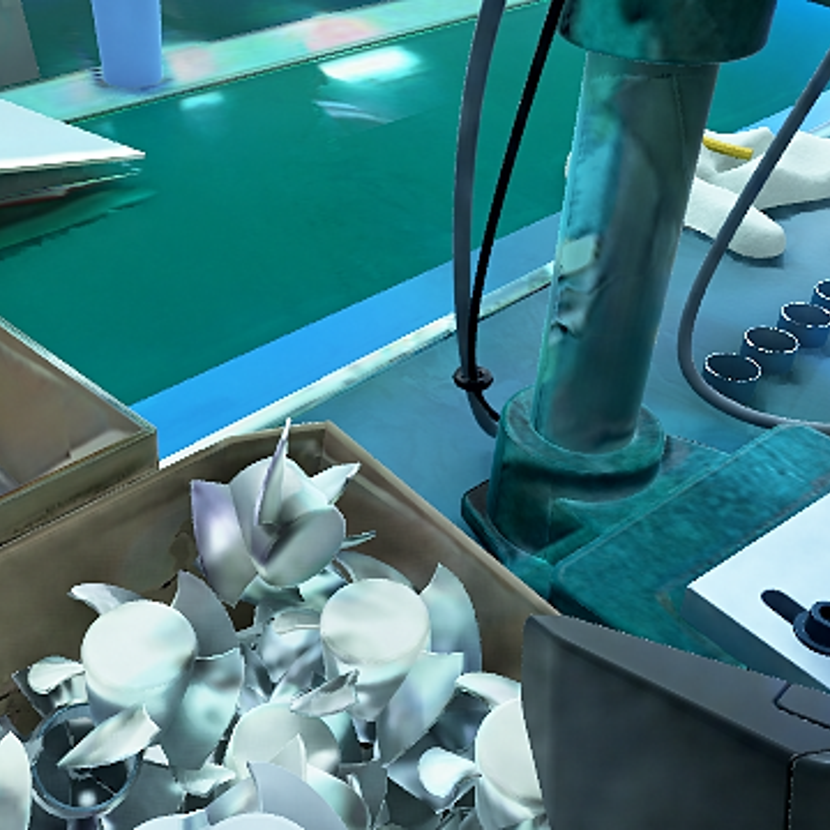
[request] Is the boxed fan rotor near (409, 632) right of the gripper or left of it?
A) left
B) right
[reply] B
[request] Is the boxed fan rotor near (409, 632) still farther away than 6 inches along the line the tool tip is pointing?
A) Yes
B) No
[reply] B
[request] How far does the arm still need to advance before the fingertips are even with the dark blue ring near (778, 342)?
A) 7.0 inches
B) 13.5 inches
[reply] B
